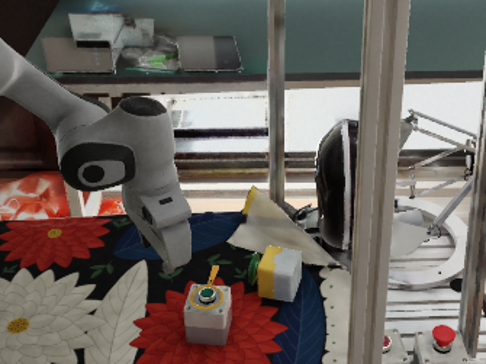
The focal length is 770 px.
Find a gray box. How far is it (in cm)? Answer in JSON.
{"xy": [218, 328], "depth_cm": 130.0}
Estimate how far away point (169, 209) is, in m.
1.191
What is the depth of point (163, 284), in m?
1.460
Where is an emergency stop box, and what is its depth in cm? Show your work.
Pixel: (434, 363)
Endpoints: (413, 358), (468, 358)
Apparent span = 468 - 413 = 55 px
Actual span ≈ 8.8 cm
Distance = focal length * actual span / apparent span = 770 * 8.8 / 55 = 123.2 cm
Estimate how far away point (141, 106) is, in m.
1.167
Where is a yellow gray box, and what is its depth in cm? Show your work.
Pixel: (282, 266)
Endpoints: (248, 268), (301, 277)
Apparent span = sqrt((301 - 248)^2 + (277 - 268)^2) = 54 px
Actual span ≈ 10.1 cm
Distance = focal length * actual span / apparent span = 770 * 10.1 / 54 = 144.0 cm
